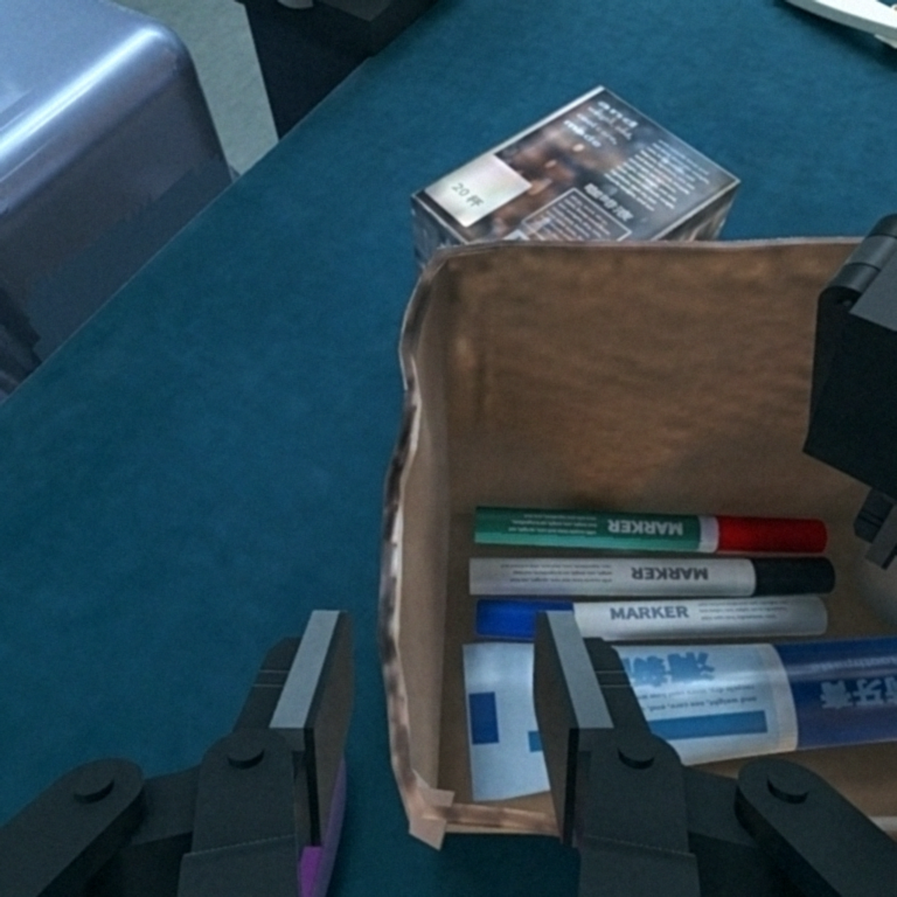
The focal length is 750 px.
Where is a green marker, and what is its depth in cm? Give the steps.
Position in the image: (695, 539)
Edges: (475, 523), (718, 534)
Apparent span = √((718 - 475)² + (534 - 523)²) = 243 px
Real span ≈ 9.8 cm
Distance = focal length × real span / apparent span = 750 × 9.8 / 243 = 30.2 cm
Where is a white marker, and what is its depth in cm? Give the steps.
Position in the image: (540, 570)
Edges: (469, 576), (754, 576)
Apparent span = 754 - 469 = 285 px
Real span ≈ 11.2 cm
Distance = focal length × real span / apparent span = 750 × 11.2 / 285 = 29.5 cm
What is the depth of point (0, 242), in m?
0.414
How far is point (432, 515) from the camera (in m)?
0.207
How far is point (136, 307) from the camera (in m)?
0.386
